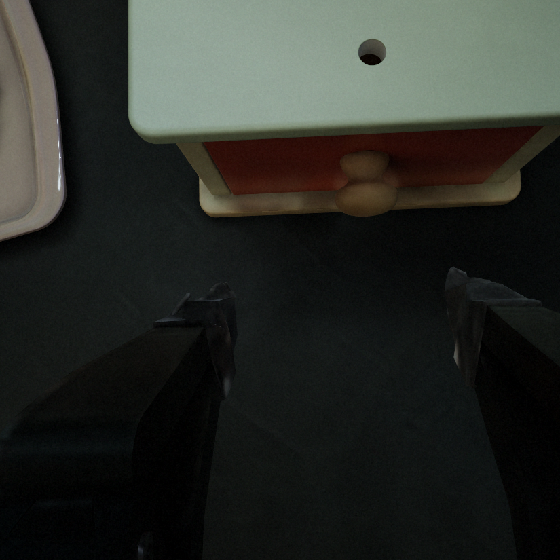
Question: Which is closer to where the photo was taken from, the point at (267, 513) or the point at (475, 358)? Tell me briefly.
Answer: I'd say the point at (475, 358).

Question: Give me the direct distance from the point at (518, 245) to the point at (437, 105). (Unit: metres) Tell me briefly.
Answer: Roughly 0.124 m.

Question: please estimate depth for the point at (360, 463)
(Unit: metres) Tell me briefly.
Answer: I'd estimate 0.250 m.

